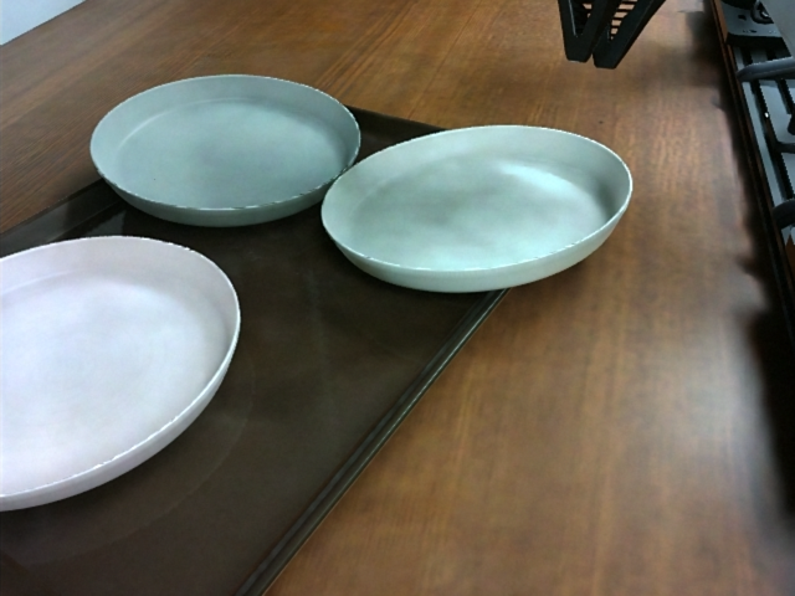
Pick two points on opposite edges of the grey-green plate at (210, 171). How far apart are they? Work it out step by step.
Real span ≈ 18.5 cm
Edge pixels: (90, 150), (358, 150)
Span in the image = 358 - 90 = 268 px
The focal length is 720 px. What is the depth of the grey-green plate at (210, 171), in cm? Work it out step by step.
Distance from the camera = focal length · real span / span in the image = 720 · 18.5 / 268 = 49.7 cm
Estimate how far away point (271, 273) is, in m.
0.42
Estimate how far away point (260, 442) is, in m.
0.33
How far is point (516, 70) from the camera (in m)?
0.66
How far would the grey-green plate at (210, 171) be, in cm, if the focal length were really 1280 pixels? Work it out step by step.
Distance from the camera = focal length · real span / span in the image = 1280 · 18.5 / 268 = 88.4 cm
